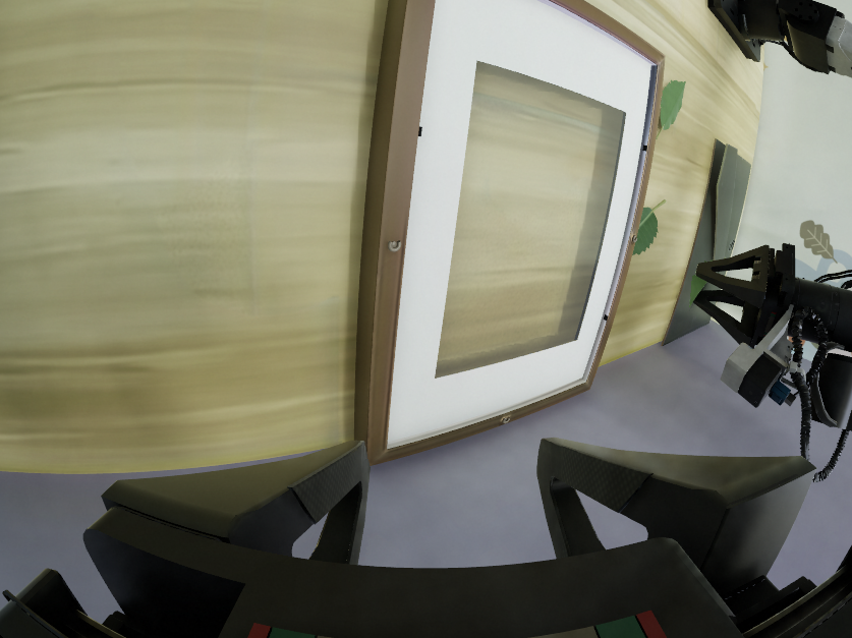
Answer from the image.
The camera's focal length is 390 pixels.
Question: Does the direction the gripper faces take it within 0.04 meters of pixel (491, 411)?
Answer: no

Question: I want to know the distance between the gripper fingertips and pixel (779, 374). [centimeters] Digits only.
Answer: 29

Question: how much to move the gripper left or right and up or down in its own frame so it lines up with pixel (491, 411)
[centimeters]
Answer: 4 right; 7 down

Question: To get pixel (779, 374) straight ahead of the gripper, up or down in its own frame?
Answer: down

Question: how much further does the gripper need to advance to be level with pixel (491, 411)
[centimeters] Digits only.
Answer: 19

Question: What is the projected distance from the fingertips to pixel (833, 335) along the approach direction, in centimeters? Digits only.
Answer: 11

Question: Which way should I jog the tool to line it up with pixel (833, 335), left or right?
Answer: right

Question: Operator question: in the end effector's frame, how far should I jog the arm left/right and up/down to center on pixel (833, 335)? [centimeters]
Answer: 35 right; 1 down

